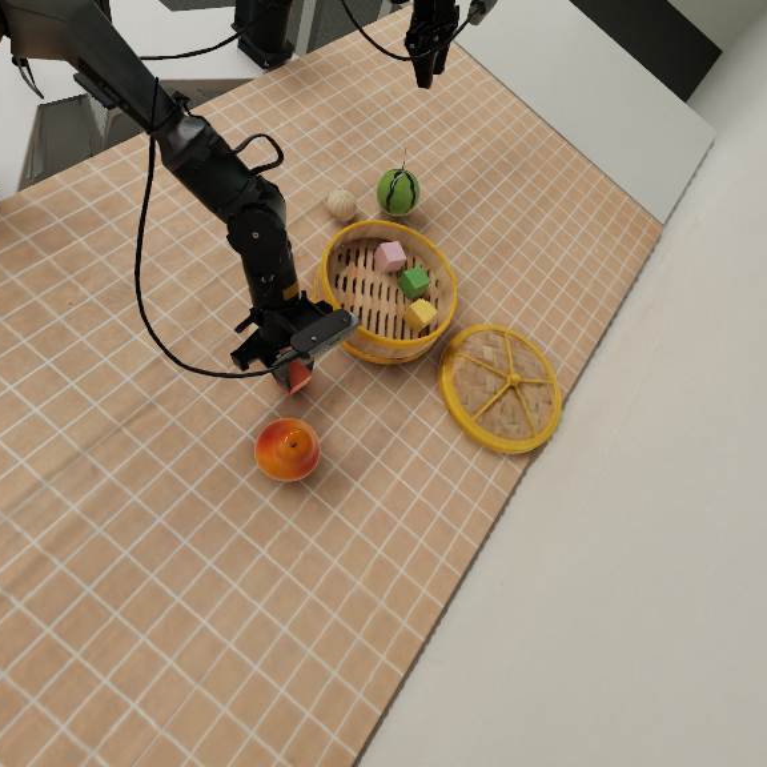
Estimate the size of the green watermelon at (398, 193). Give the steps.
True size ≈ 7.4 cm
Endpoints: (386, 173), (410, 211)
Apparent size = √((410 − 386)² + (211 − 173)²) = 45 px
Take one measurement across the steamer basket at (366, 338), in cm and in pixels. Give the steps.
True size ≈ 21.2 cm
Endpoints: (321, 261), (448, 324)
Apparent size = √((448 − 321)² + (324 − 261)²) = 142 px
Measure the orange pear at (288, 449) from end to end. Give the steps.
True size ≈ 8.0 cm
Endpoints: (254, 449), (320, 449)
Apparent size = 320 − 254 = 66 px
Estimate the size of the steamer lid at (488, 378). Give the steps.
True size ≈ 22.2 cm
Endpoints: (450, 340), (548, 438)
Apparent size = √((548 − 450)² + (438 − 340)²) = 139 px
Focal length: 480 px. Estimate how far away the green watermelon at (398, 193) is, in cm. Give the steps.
Depth = focal length × true size ÷ apparent size = 480 × 7.4 ÷ 45 = 78.9 cm
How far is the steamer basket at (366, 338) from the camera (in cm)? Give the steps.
Depth = focal length × true size ÷ apparent size = 480 × 21.2 ÷ 142 = 71.7 cm
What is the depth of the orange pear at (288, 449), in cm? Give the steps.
Depth = focal length × true size ÷ apparent size = 480 × 8.0 ÷ 66 = 58.2 cm
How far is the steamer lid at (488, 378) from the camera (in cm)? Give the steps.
Depth = focal length × true size ÷ apparent size = 480 × 22.2 ÷ 139 = 76.7 cm
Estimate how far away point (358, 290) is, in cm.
75.2
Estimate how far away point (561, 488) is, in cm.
63.1
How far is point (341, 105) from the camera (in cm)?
93.4
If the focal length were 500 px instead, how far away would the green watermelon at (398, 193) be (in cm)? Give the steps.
Depth = focal length × true size ÷ apparent size = 500 × 7.4 ÷ 45 = 82.2 cm
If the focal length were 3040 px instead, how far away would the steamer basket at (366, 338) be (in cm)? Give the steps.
Depth = focal length × true size ÷ apparent size = 3040 × 21.2 ÷ 142 = 453.9 cm
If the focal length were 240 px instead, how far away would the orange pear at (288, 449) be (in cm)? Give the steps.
Depth = focal length × true size ÷ apparent size = 240 × 8.0 ÷ 66 = 29.1 cm
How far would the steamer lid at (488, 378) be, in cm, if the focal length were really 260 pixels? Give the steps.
Depth = focal length × true size ÷ apparent size = 260 × 22.2 ÷ 139 = 41.5 cm
